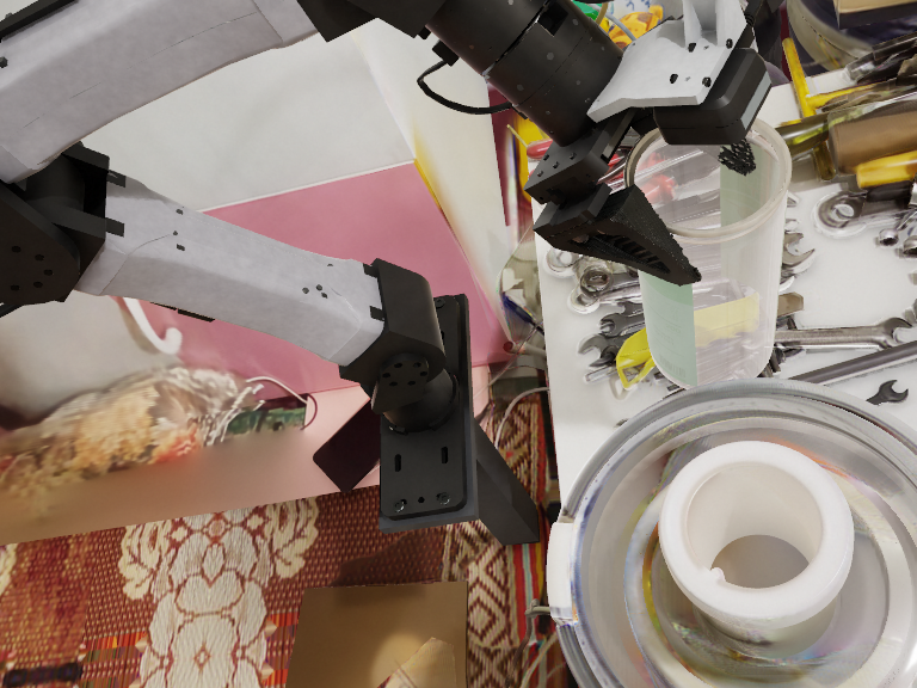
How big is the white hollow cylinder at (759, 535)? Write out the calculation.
Actual size ≈ 7.4 cm
Edges: (659, 535), (853, 535)
Size in the image = 853 − 659 = 194 px
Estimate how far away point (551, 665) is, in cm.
93.7
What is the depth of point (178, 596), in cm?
111.6
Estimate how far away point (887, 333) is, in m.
0.678
